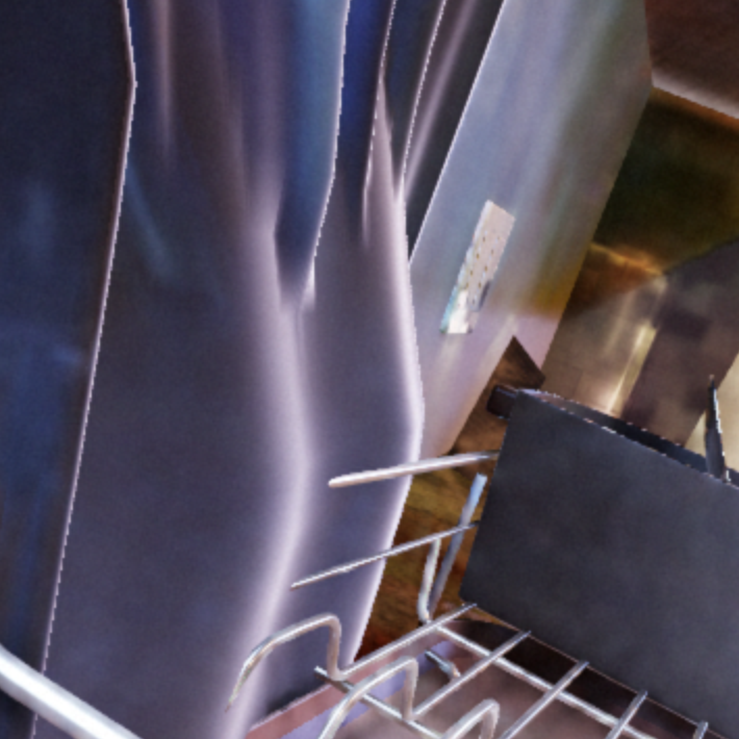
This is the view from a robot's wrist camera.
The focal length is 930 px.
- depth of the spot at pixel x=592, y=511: 40 cm
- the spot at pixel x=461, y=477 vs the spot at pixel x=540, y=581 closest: The spot at pixel x=540, y=581
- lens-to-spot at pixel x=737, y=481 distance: 42 cm
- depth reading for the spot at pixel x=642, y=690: 40 cm
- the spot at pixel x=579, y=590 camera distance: 41 cm
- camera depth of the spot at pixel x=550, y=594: 42 cm
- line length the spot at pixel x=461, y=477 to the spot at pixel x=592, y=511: 50 cm
